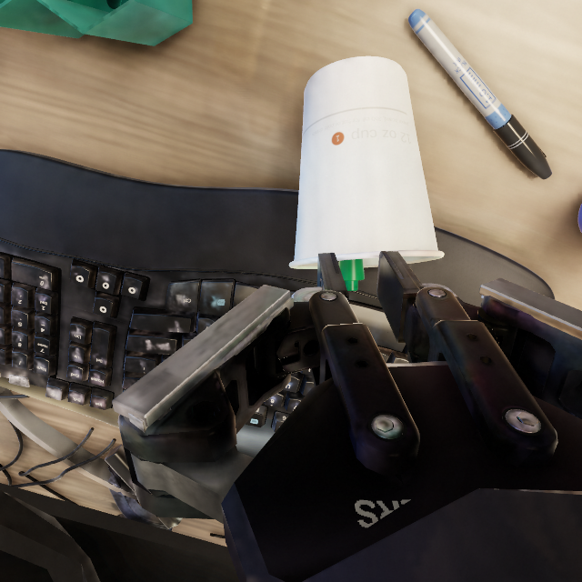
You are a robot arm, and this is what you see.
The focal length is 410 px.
Query: From the wrist camera, does the marker at pixel (442, 53) show up left or right of the gripper?
Result: right
Query: How far does the arm still need to advance before the fingertips are even with the marker at pixel (442, 53)?
Result: 0.127 meters
Query: The white cup at pixel (352, 217) — depth?
Result: 0.209 meters
Query: Alignment to the spot at (393, 217), two components please: lateral and vertical.
Result: right 0.026 meters / up 0.010 meters
Query: How far do the fingertips need to slide left or right to match up with the spot at (482, 214)?
Result: right 0.116 meters
